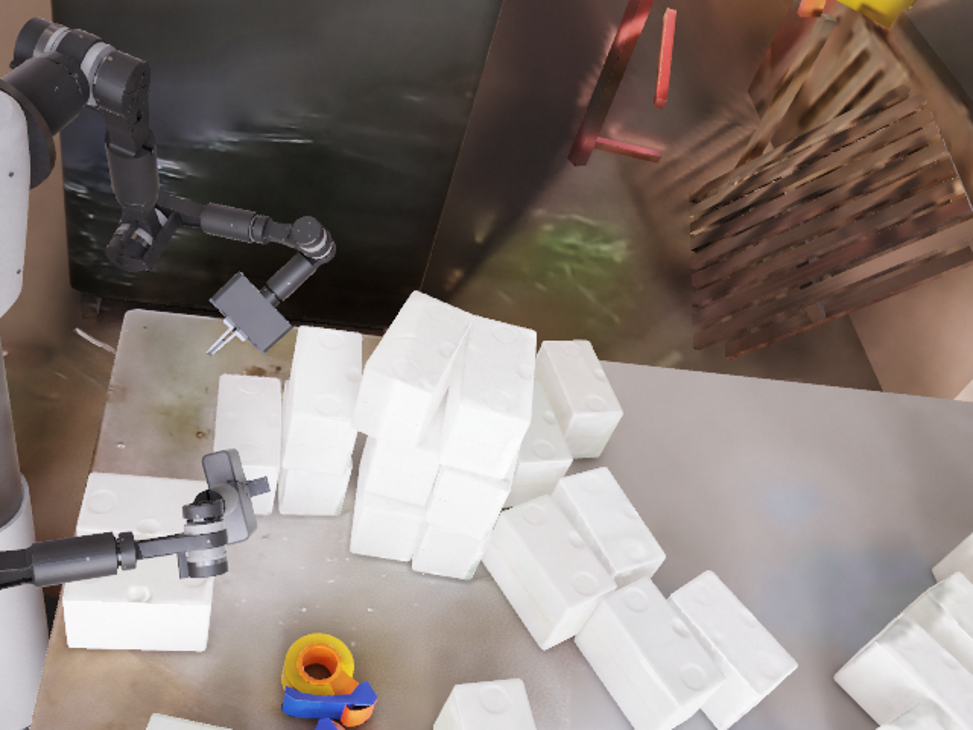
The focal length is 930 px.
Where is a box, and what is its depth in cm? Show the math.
Position in the image: (656, 669)
Endpoints: (600, 599), (690, 716)
Size in the image = sqrt((690 - 600)^2 + (716 - 599)^2) = 148 px
Real size: about 25.1 cm
Distance = focal length * real size / size in the image = 930 * 25.1 / 148 = 157.7 cm
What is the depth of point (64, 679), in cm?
149.6
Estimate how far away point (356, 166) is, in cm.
270.1
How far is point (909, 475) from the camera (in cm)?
229.6
